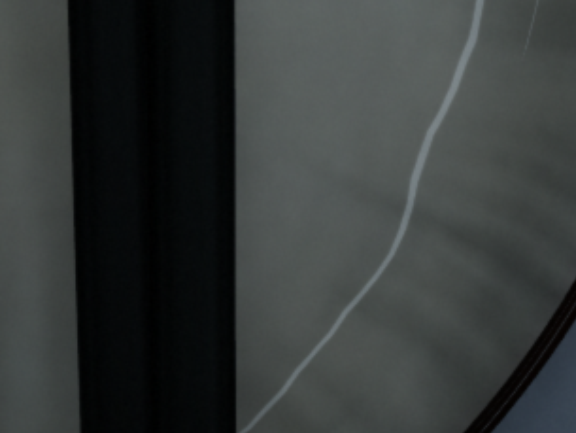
**Say whether the black chopstick at column 208, row 48 is located less than 70 millimetres from the camera that shot this.**
No

**What's the length of the vector from the black chopstick at column 208, row 48 to the point at column 95, row 72?**
~7 millimetres

**Which is closer: the point at column 95, row 72, the point at column 261, row 36?**
The point at column 95, row 72

**Estimate the distance between the camera and the point at column 444, row 167.**
~146 millimetres

